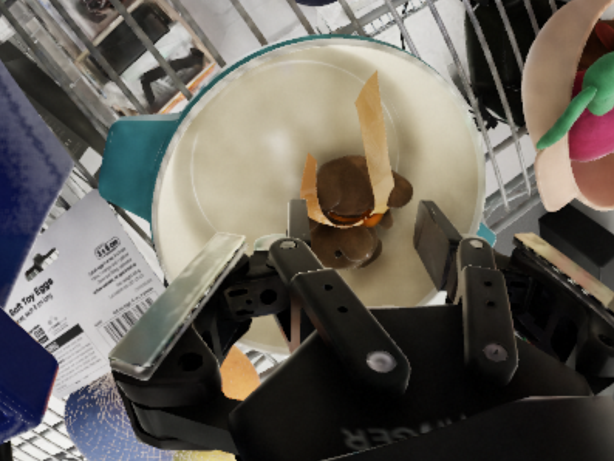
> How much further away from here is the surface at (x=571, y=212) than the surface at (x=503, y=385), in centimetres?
112.3 centimeters, approximately.
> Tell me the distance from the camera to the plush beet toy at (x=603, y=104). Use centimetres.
About 14.1 centimeters.
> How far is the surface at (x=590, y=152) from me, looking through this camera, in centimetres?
Close to 17.7 centimeters.
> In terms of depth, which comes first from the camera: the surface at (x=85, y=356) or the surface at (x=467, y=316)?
Going with the surface at (x=467, y=316).
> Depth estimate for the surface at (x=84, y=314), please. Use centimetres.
17.3 centimeters, roughly.
